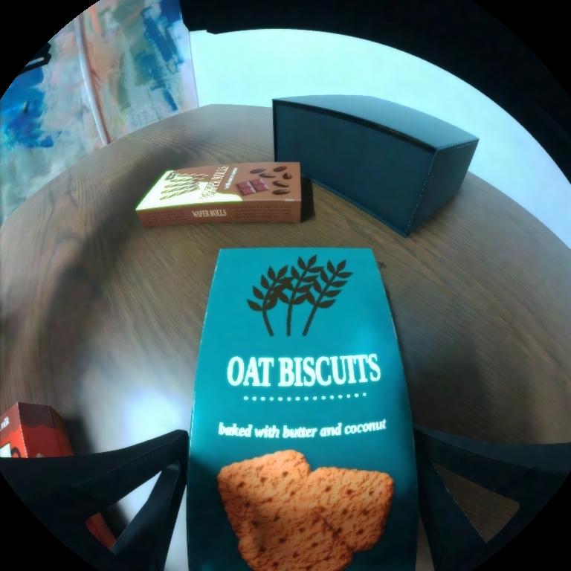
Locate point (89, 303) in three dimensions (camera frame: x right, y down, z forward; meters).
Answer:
(-0.156, 0.014, 0.141)

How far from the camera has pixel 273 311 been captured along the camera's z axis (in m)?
0.092

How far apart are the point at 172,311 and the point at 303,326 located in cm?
9.4

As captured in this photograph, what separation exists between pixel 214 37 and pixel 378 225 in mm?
960

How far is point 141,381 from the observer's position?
0.110 m

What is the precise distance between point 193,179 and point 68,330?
0.175m

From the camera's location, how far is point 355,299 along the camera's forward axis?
0.095 metres

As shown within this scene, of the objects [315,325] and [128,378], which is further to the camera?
[128,378]

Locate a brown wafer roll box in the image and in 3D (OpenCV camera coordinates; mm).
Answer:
(184,189), at (-92, -87, 188)

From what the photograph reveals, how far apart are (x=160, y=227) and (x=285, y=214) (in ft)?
0.380

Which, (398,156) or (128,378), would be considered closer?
(128,378)

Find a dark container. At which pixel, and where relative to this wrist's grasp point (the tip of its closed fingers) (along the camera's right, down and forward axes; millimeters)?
[389,195], offset (81, -138, 97)

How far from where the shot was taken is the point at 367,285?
0.099 metres

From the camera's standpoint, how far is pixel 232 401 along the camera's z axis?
0.233ft

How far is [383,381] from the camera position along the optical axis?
7.4 centimetres

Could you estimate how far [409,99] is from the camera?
1.117 feet

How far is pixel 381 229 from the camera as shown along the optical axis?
0.609 feet

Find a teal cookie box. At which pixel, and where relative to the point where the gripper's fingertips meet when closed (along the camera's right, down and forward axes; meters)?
(261, 421), offset (-0.013, -0.020, -0.008)

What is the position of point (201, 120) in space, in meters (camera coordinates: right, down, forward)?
(-0.208, -0.410, 0.459)

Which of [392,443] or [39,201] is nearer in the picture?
[392,443]
